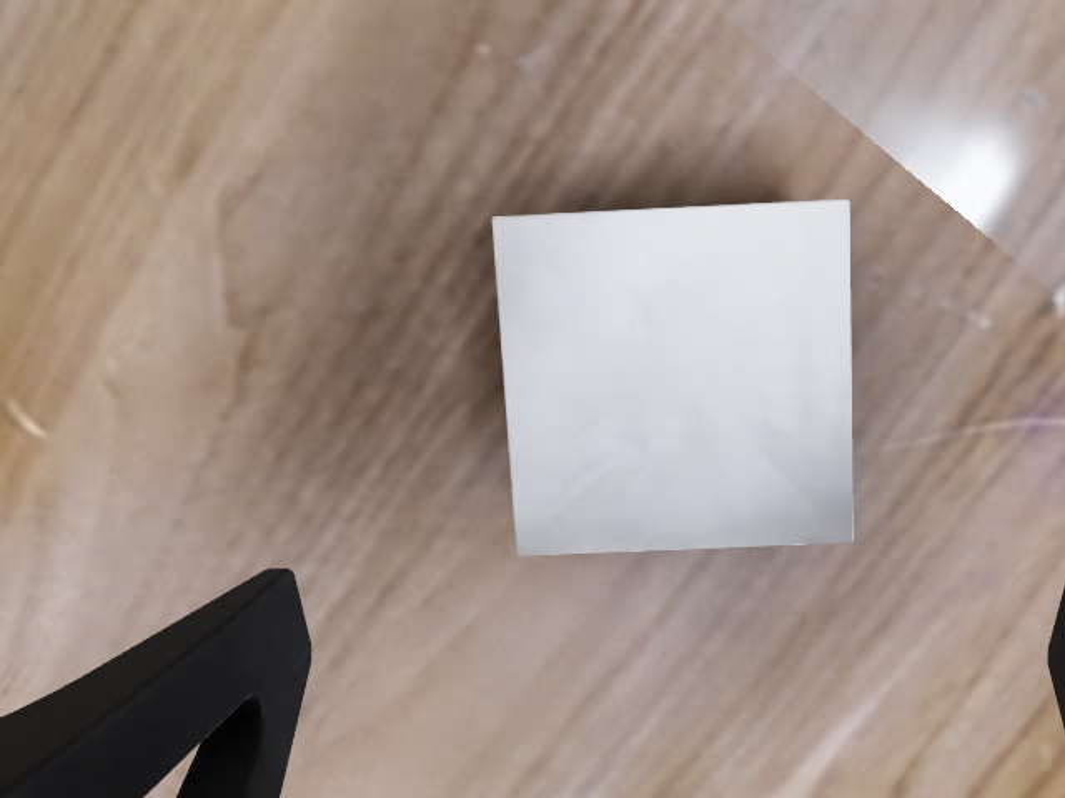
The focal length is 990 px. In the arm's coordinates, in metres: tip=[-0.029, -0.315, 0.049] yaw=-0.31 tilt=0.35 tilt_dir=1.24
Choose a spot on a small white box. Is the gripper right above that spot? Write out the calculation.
Small white box: pixel (616, 421)
Spot straight below the gripper: (672, 516)
Offset right in the picture ≈ -0.008 m
Offset up in the picture ≈ 0.015 m
Picture right, in the arm's axes = (cos(yaw), sin(yaw)) = (cos(-0.31), sin(-0.31)) = (0.952, -0.305)
Picture up, in the arm's axes = (-sin(yaw), cos(yaw)) = (0.305, 0.952)
Move = offset right × picture right + offset up × picture up = -0.008 × (0.952, -0.305) + 0.015 × (0.305, 0.952) = (-0.003, 0.017) m
New position = tip + move = (-0.029, -0.315) + (-0.003, 0.017) = (-0.032, -0.298) m
Length of the move = √((-0.003)² + 0.017²) = 0.017 m
Lined up (within 0.02 m)? 0.017 < 0.02, so yes
